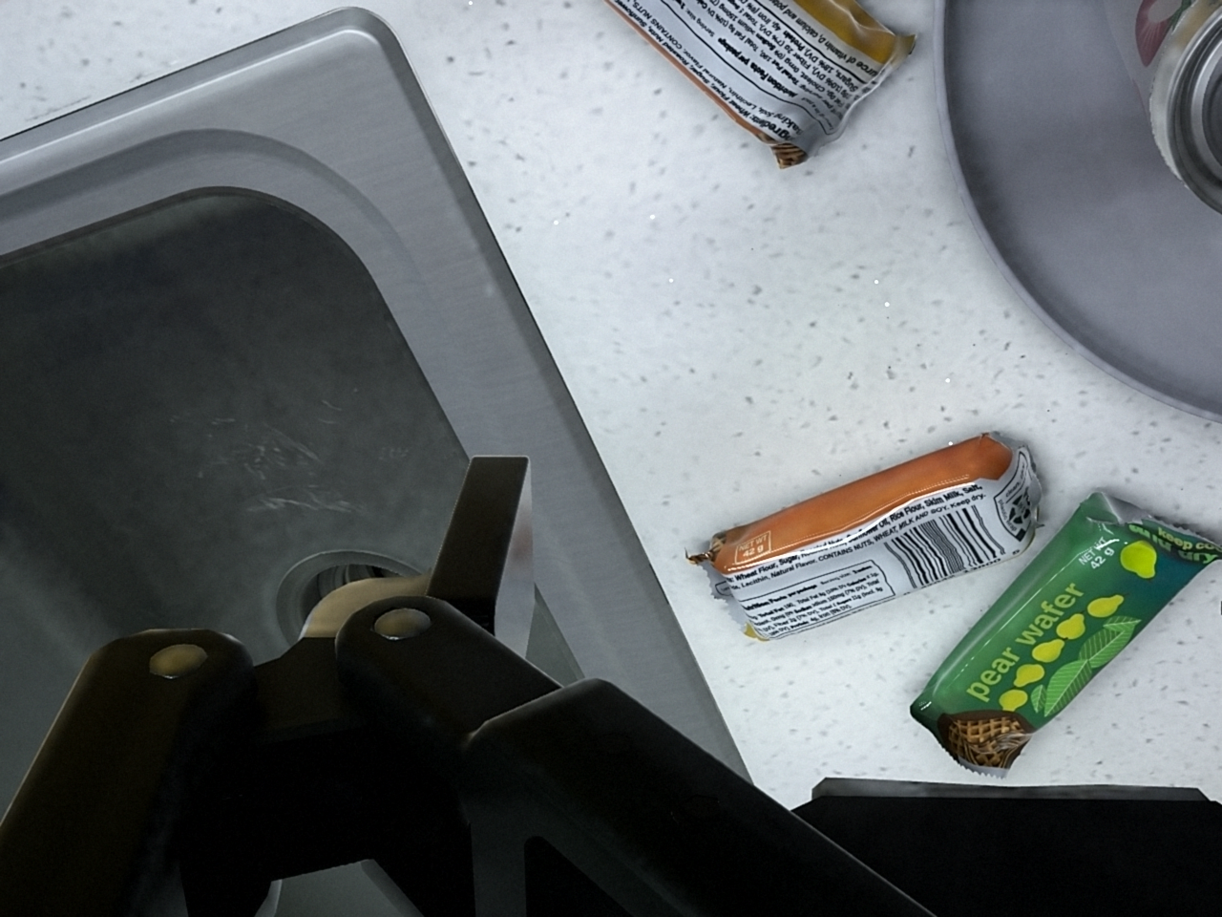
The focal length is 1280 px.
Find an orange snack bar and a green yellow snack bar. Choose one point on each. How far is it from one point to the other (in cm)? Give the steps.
Orange snack bar: pixel (883, 542), depth ≈ 42.7 cm
Green yellow snack bar: pixel (1055, 653), depth ≈ 45.0 cm
Offset across the image ≈ 7.7 cm
Depth offset = 45.0 - 42.7 = 2.3 cm
Straight-line distance = sqrt(offset across the image^2 + depth offset^2) = sqrt(7.7^2 + 2.3^2) = 8.0 cm
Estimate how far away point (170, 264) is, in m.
0.590
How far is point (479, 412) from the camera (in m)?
0.457
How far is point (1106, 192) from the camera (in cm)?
37.1
